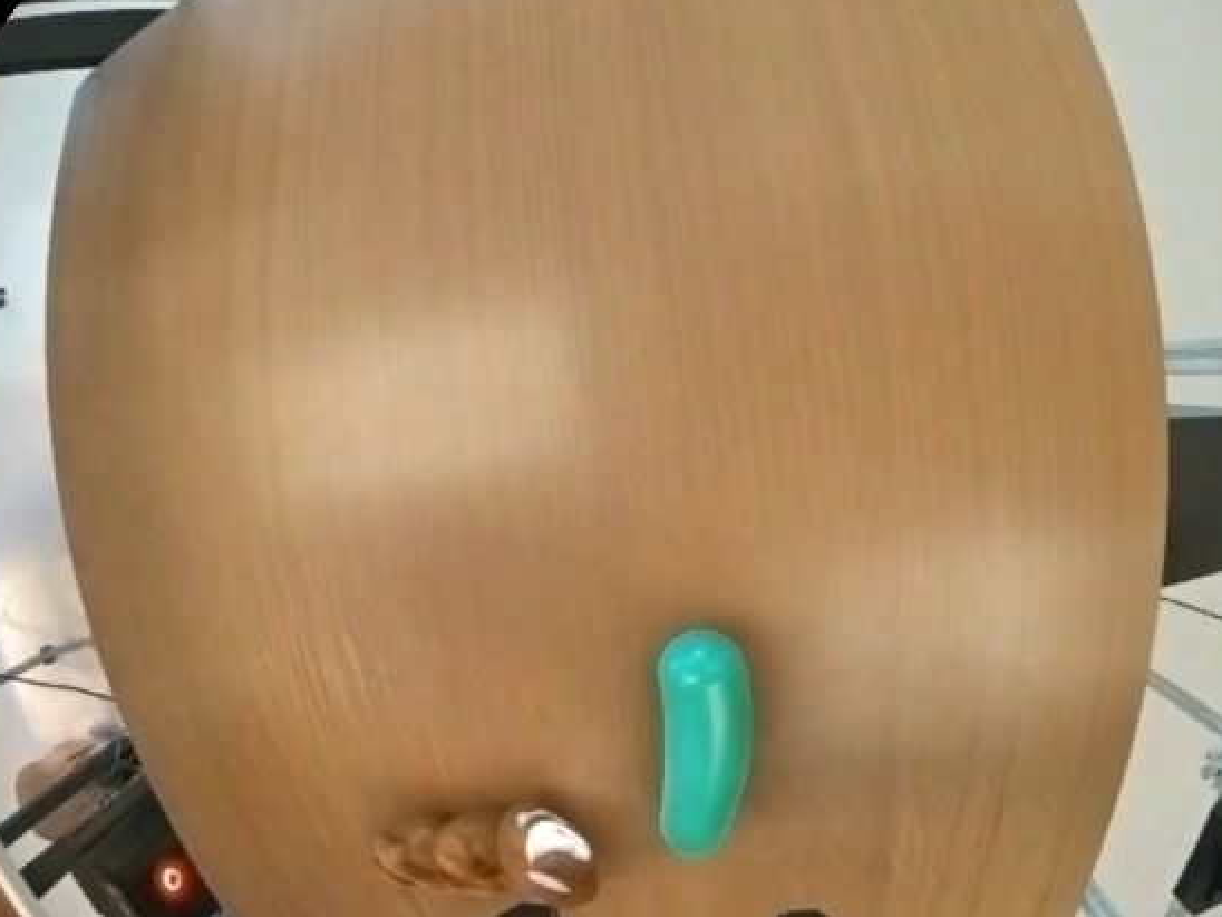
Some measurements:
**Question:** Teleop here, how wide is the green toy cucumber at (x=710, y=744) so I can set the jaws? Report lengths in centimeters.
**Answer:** 2.3 centimeters or so.

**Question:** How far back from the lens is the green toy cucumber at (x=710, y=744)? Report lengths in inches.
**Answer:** It's about 5.5 inches away.

